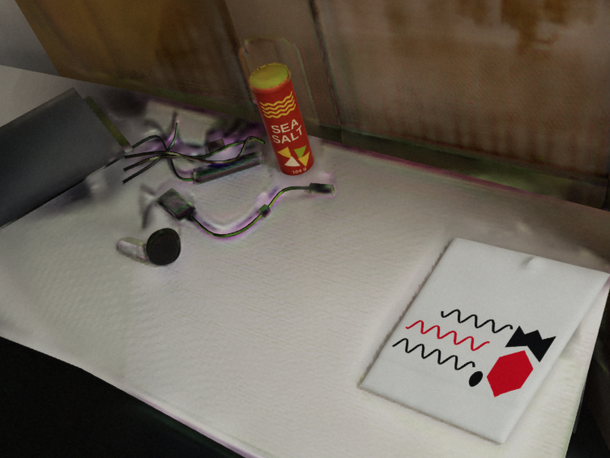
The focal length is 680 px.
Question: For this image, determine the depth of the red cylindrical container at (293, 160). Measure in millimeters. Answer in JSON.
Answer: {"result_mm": 1241}

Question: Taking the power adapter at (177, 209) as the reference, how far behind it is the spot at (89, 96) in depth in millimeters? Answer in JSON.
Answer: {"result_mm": 308}

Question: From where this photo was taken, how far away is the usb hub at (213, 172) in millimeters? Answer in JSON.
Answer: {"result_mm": 1304}

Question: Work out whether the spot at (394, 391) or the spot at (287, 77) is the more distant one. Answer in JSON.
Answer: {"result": "spot at (287, 77)"}

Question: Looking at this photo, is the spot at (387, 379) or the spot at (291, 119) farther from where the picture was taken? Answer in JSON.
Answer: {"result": "spot at (291, 119)"}

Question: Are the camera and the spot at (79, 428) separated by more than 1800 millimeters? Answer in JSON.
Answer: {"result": false}

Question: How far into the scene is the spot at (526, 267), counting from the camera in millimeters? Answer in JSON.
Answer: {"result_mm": 1007}

